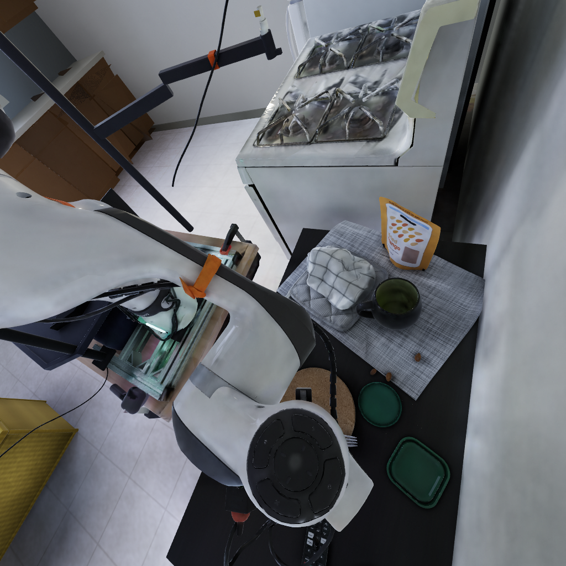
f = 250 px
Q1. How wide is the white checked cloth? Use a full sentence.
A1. Measured across, the white checked cloth comes to 18.4 cm.

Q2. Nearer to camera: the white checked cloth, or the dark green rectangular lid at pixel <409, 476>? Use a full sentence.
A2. In the depth comparison of the white checked cloth and the dark green rectangular lid at pixel <409, 476>, the closer one is the dark green rectangular lid.

